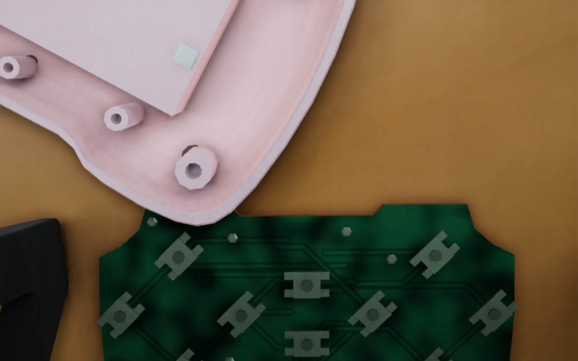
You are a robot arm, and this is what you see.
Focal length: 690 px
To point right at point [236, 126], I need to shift 18 mm left and 22 mm up.
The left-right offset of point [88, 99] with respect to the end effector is 43 mm left.
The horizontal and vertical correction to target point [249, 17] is 16 mm left and 39 mm up.
